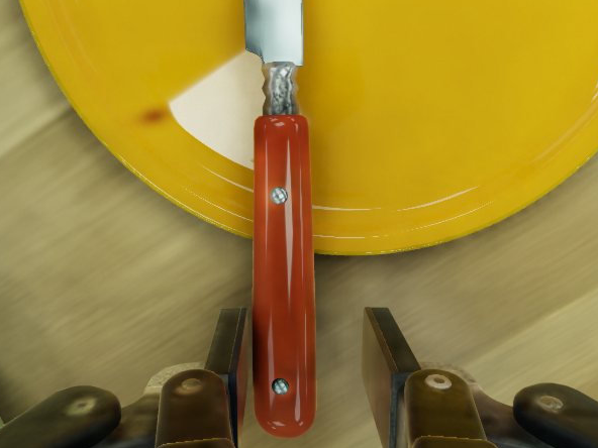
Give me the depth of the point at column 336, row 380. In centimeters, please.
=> 16.2
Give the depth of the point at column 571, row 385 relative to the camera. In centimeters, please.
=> 16.7
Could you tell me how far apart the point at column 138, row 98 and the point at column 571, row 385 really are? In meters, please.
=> 0.163
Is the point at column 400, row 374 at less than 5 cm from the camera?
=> no
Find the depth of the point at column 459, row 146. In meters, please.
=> 0.144
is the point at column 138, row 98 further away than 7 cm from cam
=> yes
